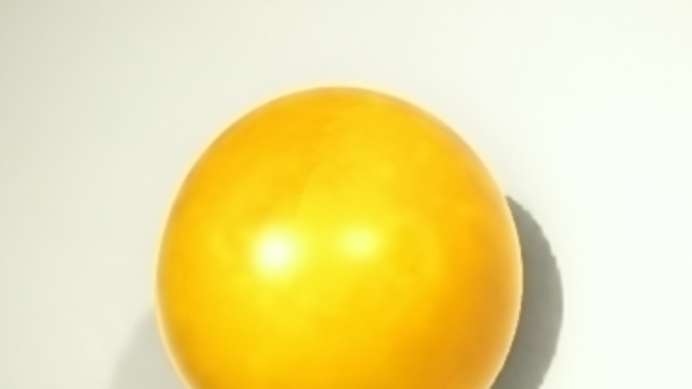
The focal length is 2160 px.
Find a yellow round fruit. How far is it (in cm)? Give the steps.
Pixel: (272, 281)
Endpoints: (167, 220), (513, 335)
Span in the image = √((513 - 167)² + (335 - 220)²) = 365 px
True span ≈ 5.6 cm
Distance from the camera = focal length · true span / span in the image = 2160 · 5.6 / 365 = 33.1 cm
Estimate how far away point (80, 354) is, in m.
0.39
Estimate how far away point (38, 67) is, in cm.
44.0
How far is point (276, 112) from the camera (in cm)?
33.1
